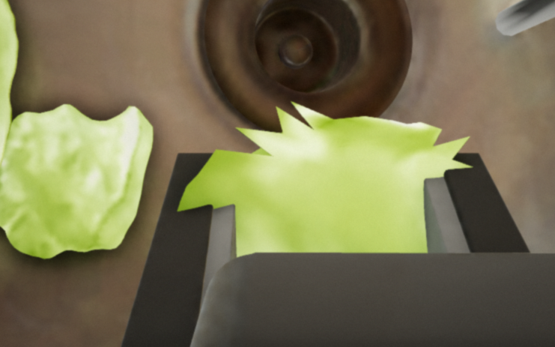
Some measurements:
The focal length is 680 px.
Query: For this photo, is the spot at (258, 129) or the lettuce leaf at (291, 195) closer to the camera?
Result: lettuce leaf at (291, 195)
Query: please estimate depth for the spot at (461, 305)
Answer in centimeters. Number only.
Result: 3
Query: how far away is the spot at (140, 31) from the camera in this shot
Answer in centimeters. Number only.
Result: 24
